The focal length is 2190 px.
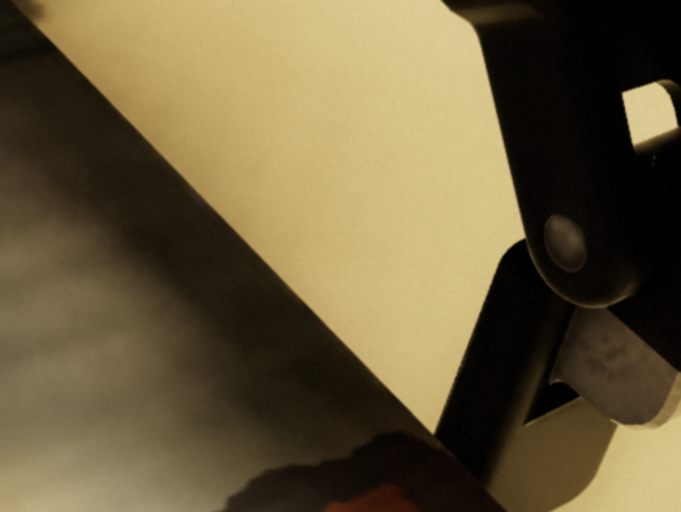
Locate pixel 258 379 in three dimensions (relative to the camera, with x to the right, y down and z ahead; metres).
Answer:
(-0.007, 0.011, 0.191)

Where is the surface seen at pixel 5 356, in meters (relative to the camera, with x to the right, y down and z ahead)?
(-0.028, 0.008, 0.186)

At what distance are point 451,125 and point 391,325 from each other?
0.038 metres

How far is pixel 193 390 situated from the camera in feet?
0.619

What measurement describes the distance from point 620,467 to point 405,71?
0.217 feet

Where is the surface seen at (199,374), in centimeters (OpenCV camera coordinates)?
(-1.2, 1.0, 19.0)

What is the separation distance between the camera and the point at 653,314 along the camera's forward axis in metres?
0.181

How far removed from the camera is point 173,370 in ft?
0.623

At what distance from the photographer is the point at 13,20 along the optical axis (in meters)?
0.220

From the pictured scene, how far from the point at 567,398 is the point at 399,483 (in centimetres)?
3.2

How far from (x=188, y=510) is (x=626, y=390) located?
0.127 feet

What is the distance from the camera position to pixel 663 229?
0.177 metres

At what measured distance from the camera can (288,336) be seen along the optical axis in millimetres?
196

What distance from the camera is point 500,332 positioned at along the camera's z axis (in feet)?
0.629

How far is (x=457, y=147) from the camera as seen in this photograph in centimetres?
26.9

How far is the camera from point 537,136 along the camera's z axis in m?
0.177
